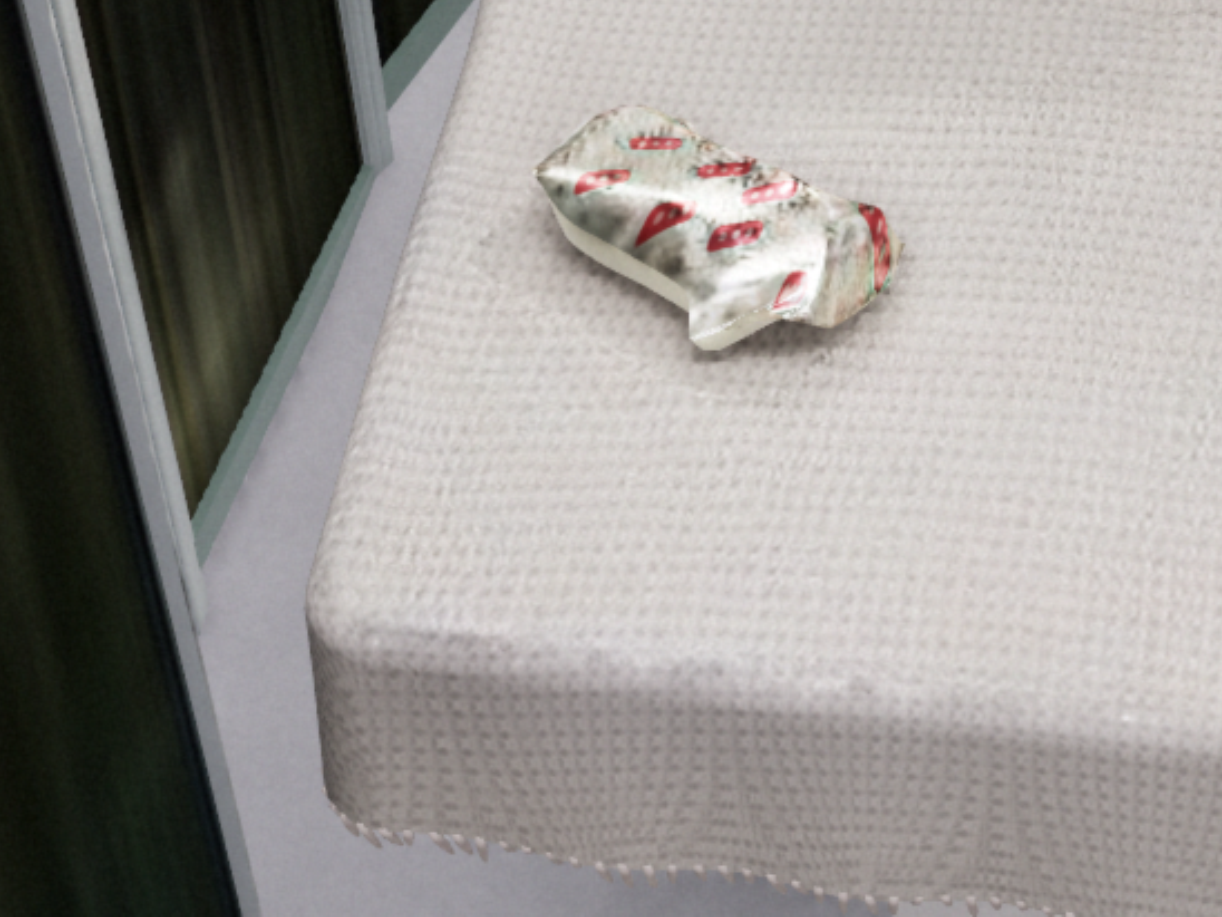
(1) Determine whether the silver snack pack located at (681, 199) is narrower than 0.12 m. (Y/N)
Solution: Y
(2) Need depth of the silver snack pack located at (681, 199) from the camera. (in m) Number only.
Solution: 1.47
(3) How long would the silver snack pack located at (681, 199) be if I held it up to a ruler (m)? Number only.
Solution: 0.15
